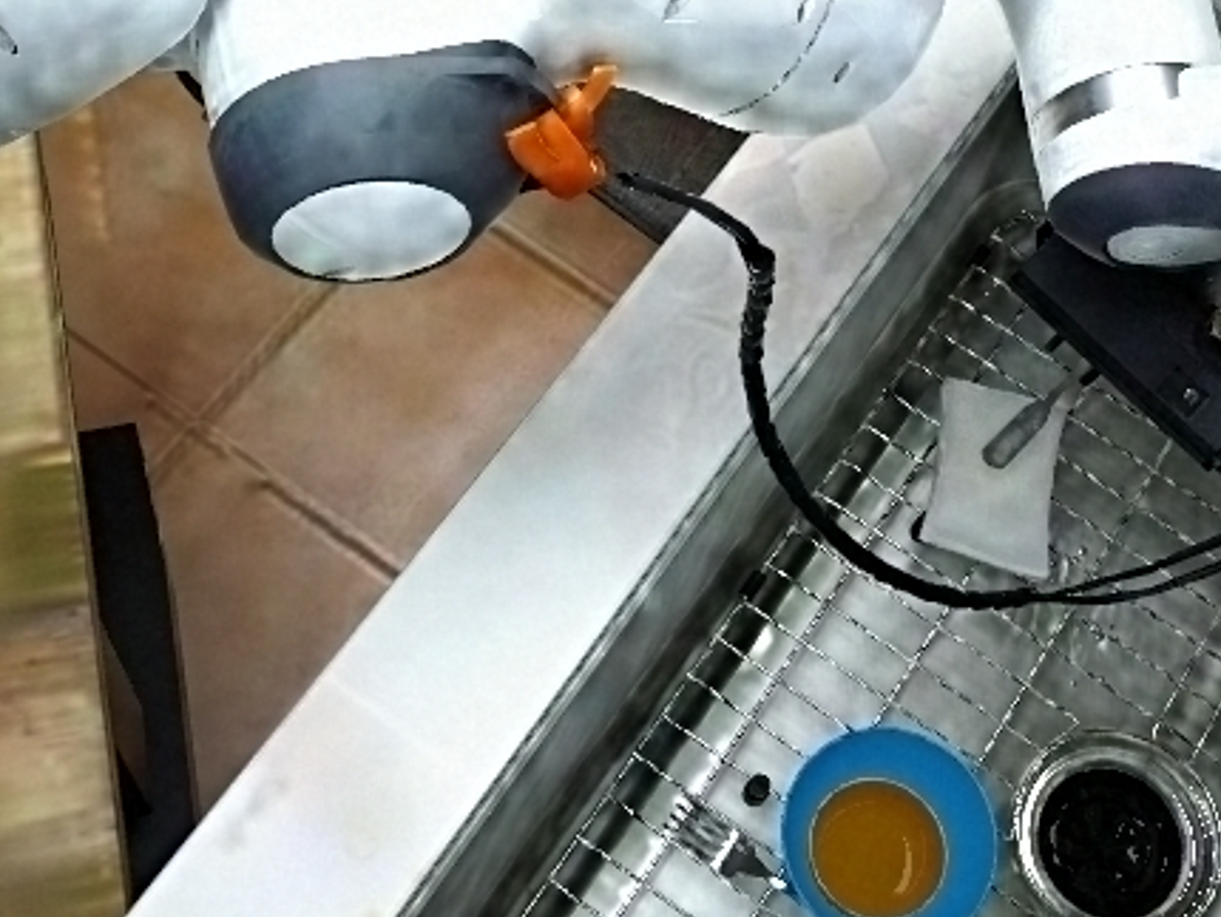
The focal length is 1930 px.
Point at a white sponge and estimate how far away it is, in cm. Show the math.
Location: (964, 515)
Edge pixels: (934, 471), (1053, 487)
Span in the image = √((1053 − 934)² + (487 − 471)²) = 120 px
True span ≈ 7.2 cm
Depth = focal length × true span / span in the image = 1930 × 7.2 / 120 = 115.8 cm
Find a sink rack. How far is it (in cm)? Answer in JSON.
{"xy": [759, 782], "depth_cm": 106.2}
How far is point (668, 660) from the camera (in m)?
1.099
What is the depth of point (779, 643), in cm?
113.1
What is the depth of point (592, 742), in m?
1.040
